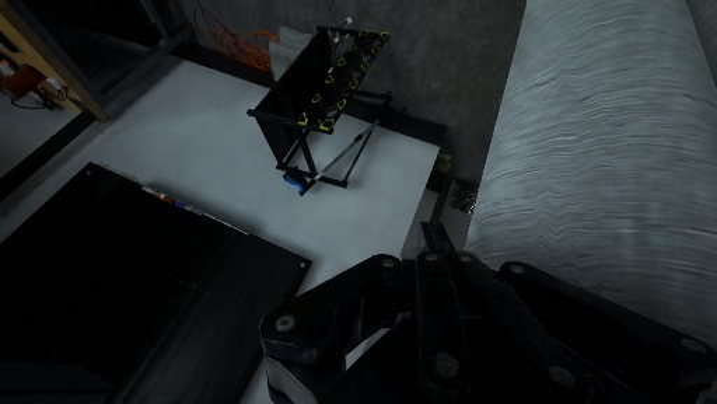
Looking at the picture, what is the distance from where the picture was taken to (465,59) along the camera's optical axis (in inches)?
53.83

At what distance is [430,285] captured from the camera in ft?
0.332

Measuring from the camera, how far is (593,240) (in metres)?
0.143

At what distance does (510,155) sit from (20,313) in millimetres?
1664

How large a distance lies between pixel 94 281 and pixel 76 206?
385 mm

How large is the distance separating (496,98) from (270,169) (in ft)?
3.667

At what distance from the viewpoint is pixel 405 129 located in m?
1.681

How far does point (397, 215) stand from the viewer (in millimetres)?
1419

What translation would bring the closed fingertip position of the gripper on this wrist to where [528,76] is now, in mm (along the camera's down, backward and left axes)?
(-117, -69, -93)

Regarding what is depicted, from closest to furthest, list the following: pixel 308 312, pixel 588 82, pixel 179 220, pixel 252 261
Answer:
pixel 308 312
pixel 588 82
pixel 252 261
pixel 179 220

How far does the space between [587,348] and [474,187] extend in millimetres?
1976

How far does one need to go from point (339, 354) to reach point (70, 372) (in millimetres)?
1435

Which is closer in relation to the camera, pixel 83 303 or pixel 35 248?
pixel 83 303

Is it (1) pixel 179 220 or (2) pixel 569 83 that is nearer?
(2) pixel 569 83

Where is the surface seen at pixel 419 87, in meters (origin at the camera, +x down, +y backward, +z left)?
(-0.576, -1.576, -0.307)

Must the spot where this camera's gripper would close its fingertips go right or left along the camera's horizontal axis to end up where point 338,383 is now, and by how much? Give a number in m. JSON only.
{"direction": "left", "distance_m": 0.043}

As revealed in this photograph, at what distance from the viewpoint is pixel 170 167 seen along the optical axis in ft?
4.937

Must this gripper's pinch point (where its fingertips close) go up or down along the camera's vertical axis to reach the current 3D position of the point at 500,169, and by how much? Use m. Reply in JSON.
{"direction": "up", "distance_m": 0.042}

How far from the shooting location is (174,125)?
1642 mm

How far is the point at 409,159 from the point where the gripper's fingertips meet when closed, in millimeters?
1448

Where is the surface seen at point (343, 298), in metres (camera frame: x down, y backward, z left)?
(0.031, -0.101, 0.005)

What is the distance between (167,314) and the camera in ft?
3.686

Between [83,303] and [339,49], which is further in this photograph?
[339,49]

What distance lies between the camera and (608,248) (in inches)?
5.41

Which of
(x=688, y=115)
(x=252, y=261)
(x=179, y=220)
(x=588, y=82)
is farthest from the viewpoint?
(x=179, y=220)

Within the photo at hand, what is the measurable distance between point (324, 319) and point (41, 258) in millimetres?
1689

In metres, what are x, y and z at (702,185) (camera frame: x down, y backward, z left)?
(-0.007, -0.140, -0.154)
